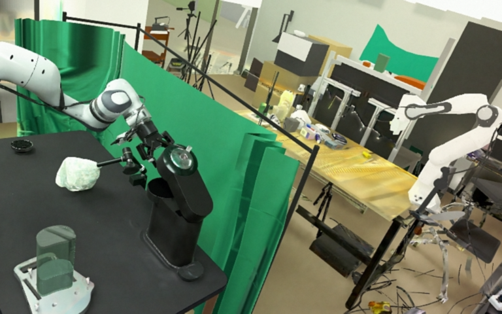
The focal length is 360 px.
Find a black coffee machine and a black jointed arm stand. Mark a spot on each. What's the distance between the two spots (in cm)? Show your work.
Black coffee machine: at (179, 191), depth ≈ 125.7 cm
Black jointed arm stand: at (133, 179), depth ≈ 174.0 cm
Gap in the image plane ≈ 31.6 cm
Depth gap = 174.0 − 125.7 = 48.3 cm
Straight-line distance = √(gap in the image plane² + depth gap²) = √(31.6² + 48.3²) = 57.7 cm
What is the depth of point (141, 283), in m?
1.28
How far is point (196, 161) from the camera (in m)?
1.34
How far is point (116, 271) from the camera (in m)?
1.30
